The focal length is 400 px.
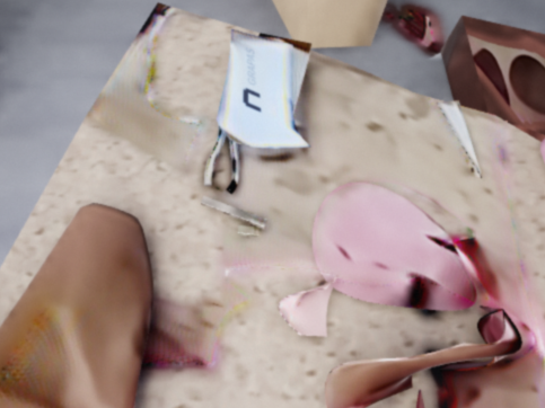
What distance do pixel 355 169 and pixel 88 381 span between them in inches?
19.04

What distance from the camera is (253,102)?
650 mm

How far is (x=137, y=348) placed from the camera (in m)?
0.480

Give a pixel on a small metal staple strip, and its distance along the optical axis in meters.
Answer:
(231, 211), 0.609 meters

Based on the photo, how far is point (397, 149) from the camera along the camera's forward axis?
2.224ft

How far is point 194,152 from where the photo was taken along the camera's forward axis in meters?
0.656

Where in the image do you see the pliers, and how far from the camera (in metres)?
[219,139], 0.653 metres

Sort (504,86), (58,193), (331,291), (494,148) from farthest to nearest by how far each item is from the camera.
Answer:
1. (504,86)
2. (494,148)
3. (58,193)
4. (331,291)

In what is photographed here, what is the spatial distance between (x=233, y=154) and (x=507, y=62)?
161.2 centimetres

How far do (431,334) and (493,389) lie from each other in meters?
0.100

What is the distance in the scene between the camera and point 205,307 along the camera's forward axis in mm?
561

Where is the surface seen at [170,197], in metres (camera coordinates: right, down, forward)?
(-0.162, -0.009, 0.623)

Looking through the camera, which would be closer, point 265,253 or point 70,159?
point 265,253

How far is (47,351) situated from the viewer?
443mm

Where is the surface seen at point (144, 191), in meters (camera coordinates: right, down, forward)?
(-0.204, -0.020, 0.625)

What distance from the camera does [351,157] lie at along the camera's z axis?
66.8 cm

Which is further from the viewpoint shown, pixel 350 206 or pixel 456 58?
pixel 456 58

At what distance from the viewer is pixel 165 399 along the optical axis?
1.678ft

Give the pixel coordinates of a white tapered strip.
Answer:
(449, 114)

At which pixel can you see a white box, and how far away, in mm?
(278, 83), 666 mm

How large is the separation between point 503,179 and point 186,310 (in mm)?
537
